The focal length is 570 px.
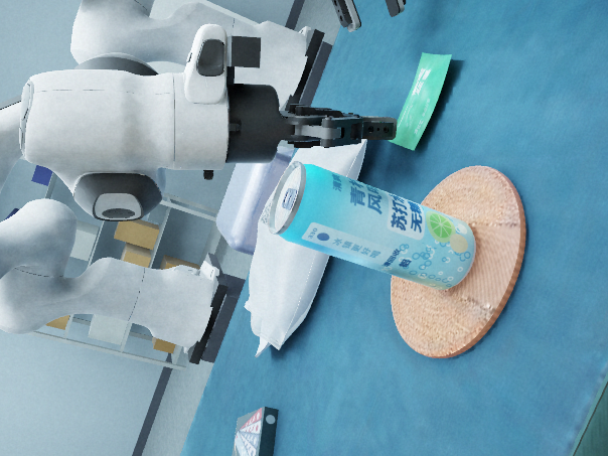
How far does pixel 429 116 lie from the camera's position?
0.548 metres

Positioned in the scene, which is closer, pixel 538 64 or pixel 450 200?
pixel 538 64

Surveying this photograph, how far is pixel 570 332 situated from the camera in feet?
1.101

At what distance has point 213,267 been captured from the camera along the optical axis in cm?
117.0

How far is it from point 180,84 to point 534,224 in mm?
307

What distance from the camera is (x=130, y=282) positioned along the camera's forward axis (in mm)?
1056

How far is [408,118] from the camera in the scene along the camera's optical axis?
1.934ft

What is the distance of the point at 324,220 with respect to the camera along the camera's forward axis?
1.241 ft

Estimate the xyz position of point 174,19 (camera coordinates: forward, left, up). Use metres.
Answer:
(0.951, 0.218, 0.351)

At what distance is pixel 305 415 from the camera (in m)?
0.615

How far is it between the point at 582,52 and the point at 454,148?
13.5 centimetres

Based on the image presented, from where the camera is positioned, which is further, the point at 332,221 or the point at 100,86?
the point at 100,86

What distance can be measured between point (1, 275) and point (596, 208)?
0.890 m

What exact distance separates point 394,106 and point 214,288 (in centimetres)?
58.7

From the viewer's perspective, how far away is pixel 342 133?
520 mm

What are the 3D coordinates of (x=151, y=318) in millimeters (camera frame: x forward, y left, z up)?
(1075, 290, -172)

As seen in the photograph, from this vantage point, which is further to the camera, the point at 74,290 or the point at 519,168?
the point at 74,290
